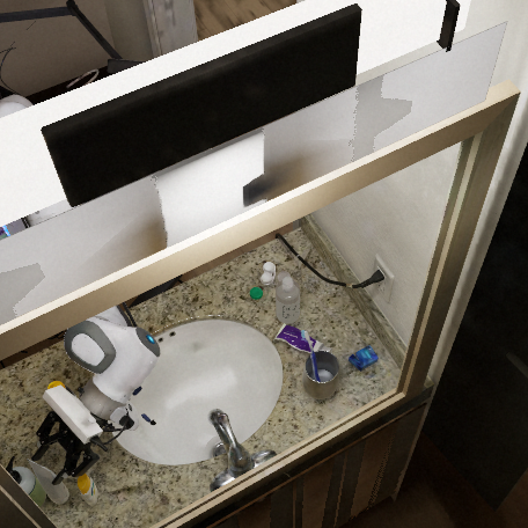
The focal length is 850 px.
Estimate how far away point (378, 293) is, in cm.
199.0
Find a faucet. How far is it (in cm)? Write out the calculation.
Location: (237, 462)
Edge pixels: (224, 413), (243, 470)
Apparent size = √((243 - 224)² + (470 - 413)²) = 60 px
Physical size ≈ 12.6 cm
Distance from the camera = focal length × physical size / apparent size = 850 × 12.6 / 60 = 178.5 cm
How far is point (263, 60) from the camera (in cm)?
77.8
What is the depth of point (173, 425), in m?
2.069
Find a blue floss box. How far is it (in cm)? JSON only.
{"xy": [359, 358], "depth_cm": 201.6}
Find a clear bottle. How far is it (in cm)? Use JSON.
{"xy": [283, 301], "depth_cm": 198.1}
